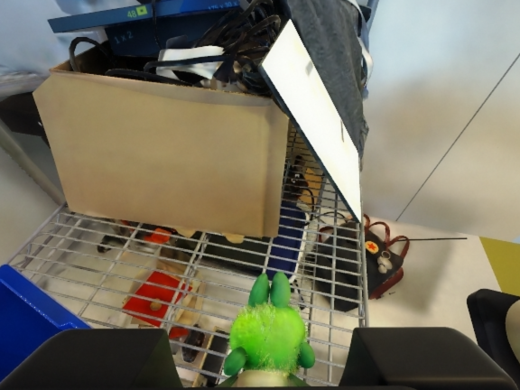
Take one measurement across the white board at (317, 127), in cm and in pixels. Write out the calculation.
Real span: about 30.4 cm
Endpoints: (273, 42), (361, 213)
Span in the image = sqrt((361 - 273)^2 + (213 - 42)^2) = 192 px
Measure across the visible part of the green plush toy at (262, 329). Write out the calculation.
Real span: about 4.3 cm
Endpoints: (230, 330), (306, 328)
Span in the image = sqrt((306 - 230)^2 + (330 - 328)^2) = 76 px
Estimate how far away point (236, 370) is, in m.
0.118
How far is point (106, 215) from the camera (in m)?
0.416
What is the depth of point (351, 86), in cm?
49.4
